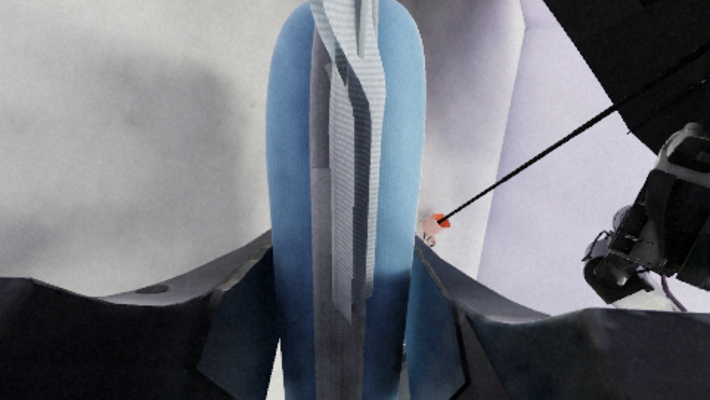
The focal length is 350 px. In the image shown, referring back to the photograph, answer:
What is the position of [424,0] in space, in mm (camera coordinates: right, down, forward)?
(79, -226, 395)

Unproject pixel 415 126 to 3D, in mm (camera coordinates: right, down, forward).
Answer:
(14, -17, 82)

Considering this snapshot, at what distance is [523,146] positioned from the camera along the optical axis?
0.913m

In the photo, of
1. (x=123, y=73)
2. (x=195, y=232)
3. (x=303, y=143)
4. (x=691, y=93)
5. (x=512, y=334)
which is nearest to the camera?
(x=512, y=334)

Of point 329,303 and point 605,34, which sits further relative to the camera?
point 605,34

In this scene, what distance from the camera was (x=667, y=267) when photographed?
1.243 feet

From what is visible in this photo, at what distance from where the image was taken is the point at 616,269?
0.462 metres

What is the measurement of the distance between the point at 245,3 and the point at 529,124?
0.877m

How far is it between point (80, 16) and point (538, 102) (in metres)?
0.974

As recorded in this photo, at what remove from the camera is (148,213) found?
0.594 ft

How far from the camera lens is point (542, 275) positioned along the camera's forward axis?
34.86 inches

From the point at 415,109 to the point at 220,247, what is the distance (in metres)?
0.179

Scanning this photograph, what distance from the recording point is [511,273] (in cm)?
92.1

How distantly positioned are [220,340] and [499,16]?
76.7 centimetres

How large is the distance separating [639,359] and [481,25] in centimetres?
66.1

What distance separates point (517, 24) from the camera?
2.637 ft

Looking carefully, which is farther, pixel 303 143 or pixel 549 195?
pixel 549 195

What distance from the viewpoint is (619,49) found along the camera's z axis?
645 millimetres

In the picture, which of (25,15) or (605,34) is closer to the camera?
(25,15)

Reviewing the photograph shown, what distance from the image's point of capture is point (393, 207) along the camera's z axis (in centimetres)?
8.7

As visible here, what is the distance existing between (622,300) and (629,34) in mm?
468

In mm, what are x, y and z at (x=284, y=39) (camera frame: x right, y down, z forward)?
(-17, -38, 84)

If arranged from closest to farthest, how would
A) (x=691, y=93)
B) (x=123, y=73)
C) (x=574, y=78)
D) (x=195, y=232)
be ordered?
(x=123, y=73) < (x=195, y=232) < (x=691, y=93) < (x=574, y=78)
